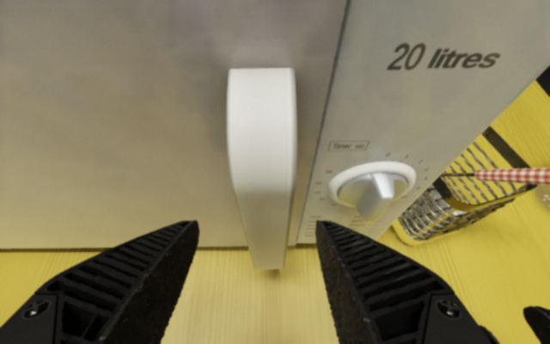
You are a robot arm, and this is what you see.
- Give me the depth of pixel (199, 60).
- 0.087 meters from the camera.
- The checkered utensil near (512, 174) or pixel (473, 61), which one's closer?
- The nearer one is pixel (473, 61).
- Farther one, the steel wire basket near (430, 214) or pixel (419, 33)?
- The steel wire basket near (430, 214) is farther.
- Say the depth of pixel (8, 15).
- Approximately 0.074 meters.
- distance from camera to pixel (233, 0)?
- Close to 0.071 meters.
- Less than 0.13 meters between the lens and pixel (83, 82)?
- yes
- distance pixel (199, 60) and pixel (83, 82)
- They're about 0.043 meters apart.
